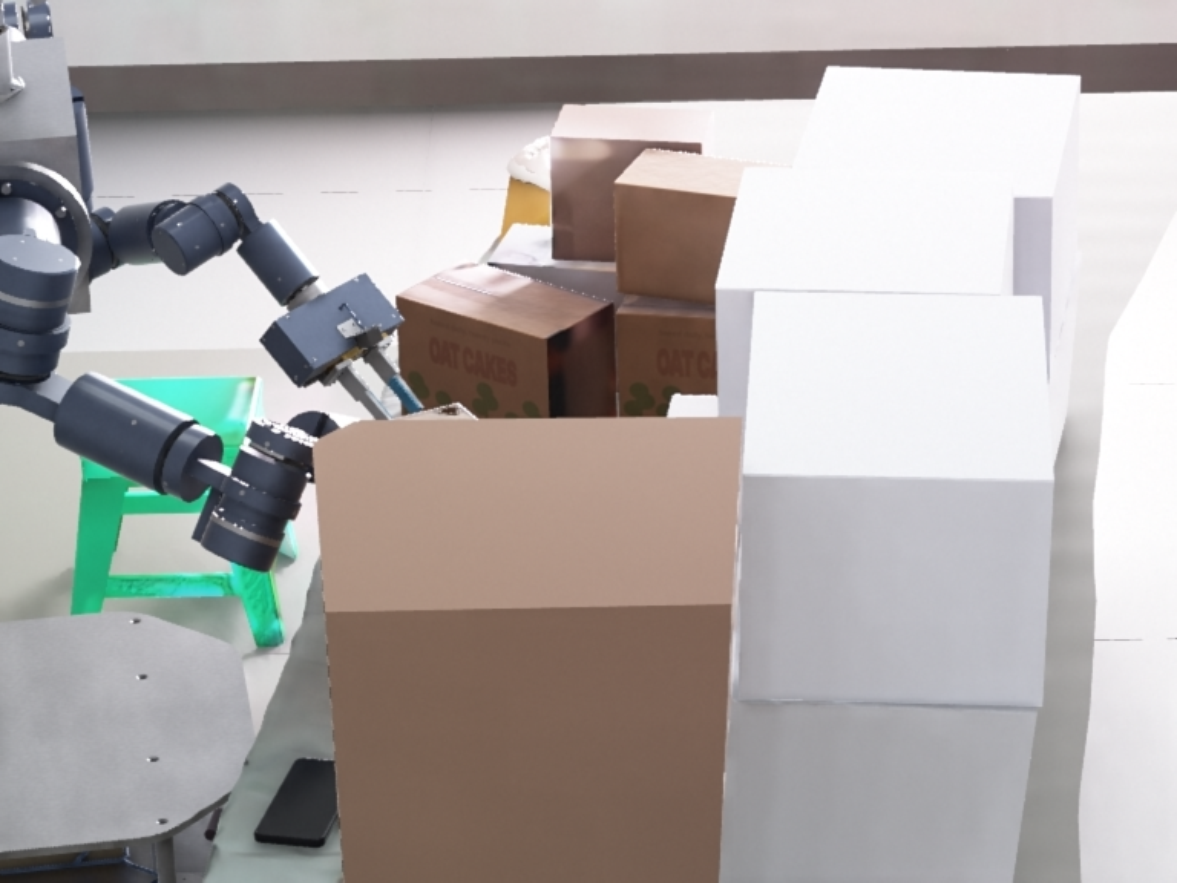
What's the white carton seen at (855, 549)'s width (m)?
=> 0.30
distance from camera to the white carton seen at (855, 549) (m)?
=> 4.67
